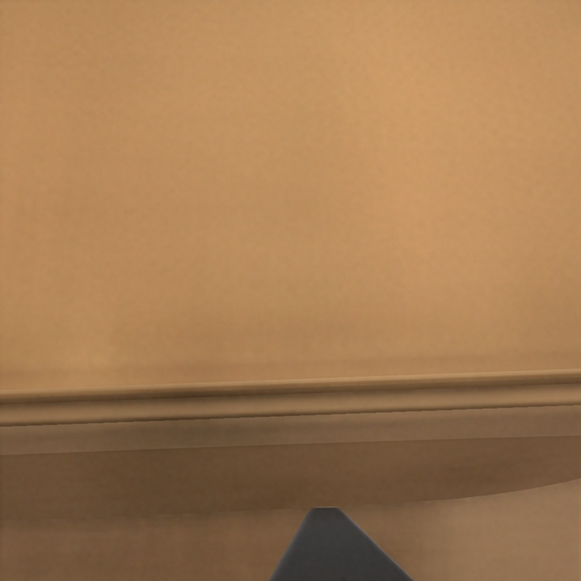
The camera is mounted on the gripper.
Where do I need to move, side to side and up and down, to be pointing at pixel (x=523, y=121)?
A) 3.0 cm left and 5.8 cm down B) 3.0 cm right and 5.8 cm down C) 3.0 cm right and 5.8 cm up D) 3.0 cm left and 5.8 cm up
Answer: C
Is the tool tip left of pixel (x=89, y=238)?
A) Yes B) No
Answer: B
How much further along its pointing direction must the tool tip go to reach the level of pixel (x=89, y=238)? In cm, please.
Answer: 0.8 cm
